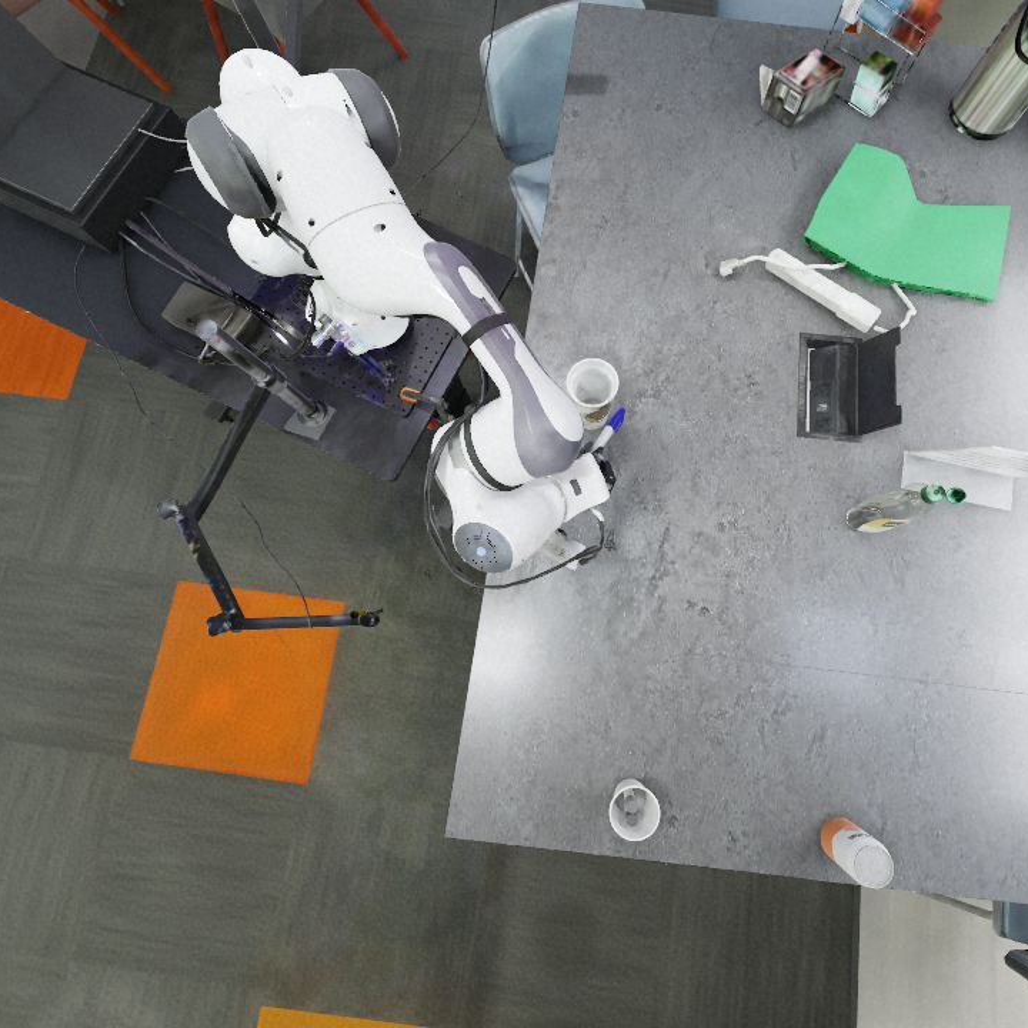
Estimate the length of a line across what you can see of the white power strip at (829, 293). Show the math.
Actual size: about 19.7 cm
Opposite edges: (789, 269), (873, 321)
Size in pixels = sqrt((873 - 789)^2 + (321 - 269)^2) = 99 px
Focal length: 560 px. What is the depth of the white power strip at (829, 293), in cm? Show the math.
Depth = focal length * actual size / size in pixels = 560 * 19.7 / 99 = 111.4 cm
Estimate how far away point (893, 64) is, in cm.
119.1
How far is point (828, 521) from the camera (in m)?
1.07
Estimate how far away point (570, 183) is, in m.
1.22
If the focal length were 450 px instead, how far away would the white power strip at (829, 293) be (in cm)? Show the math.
Depth = focal length * actual size / size in pixels = 450 * 19.7 / 99 = 89.5 cm
